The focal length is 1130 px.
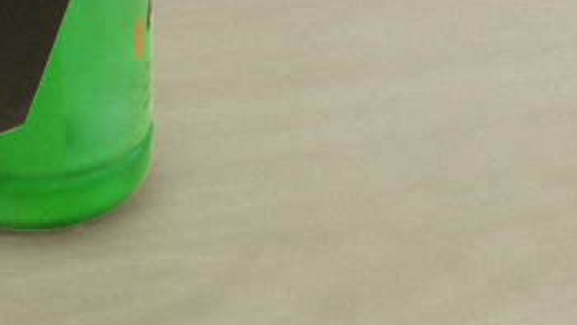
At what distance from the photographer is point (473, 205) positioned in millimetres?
348

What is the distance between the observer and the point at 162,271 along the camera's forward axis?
309mm

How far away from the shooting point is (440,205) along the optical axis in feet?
1.138

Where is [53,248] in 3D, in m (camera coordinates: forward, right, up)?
(0.313, -0.065, -0.024)

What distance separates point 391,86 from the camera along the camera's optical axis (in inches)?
15.93

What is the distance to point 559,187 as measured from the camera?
361 mm

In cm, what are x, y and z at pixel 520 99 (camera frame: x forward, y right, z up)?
(40.5, 8.3, 2.3)

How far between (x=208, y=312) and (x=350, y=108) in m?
0.117

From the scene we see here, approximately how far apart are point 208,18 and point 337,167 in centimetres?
10.6

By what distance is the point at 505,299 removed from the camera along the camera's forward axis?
1.026ft

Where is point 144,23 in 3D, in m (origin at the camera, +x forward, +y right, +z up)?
(0.305, -0.039, 0.037)

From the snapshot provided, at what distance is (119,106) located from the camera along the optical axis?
306 mm

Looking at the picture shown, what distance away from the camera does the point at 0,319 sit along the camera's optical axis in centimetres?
28.9

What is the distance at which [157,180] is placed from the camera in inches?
13.55
